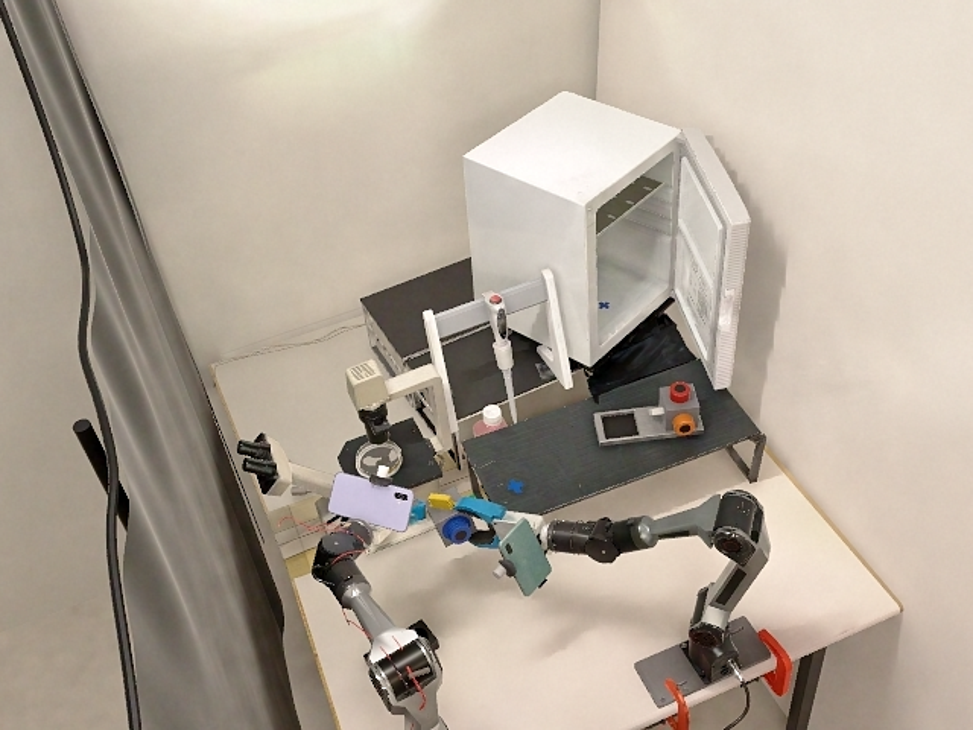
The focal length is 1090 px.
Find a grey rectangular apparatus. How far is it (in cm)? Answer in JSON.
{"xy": [671, 418], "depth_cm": 225.7}
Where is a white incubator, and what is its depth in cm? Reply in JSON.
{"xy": [569, 171], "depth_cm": 219.9}
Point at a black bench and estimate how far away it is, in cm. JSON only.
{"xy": [545, 476], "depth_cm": 224.1}
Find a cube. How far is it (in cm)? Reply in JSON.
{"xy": [438, 516], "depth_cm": 207.1}
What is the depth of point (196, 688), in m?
1.379
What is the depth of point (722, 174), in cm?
213.6
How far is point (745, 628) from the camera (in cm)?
211.8
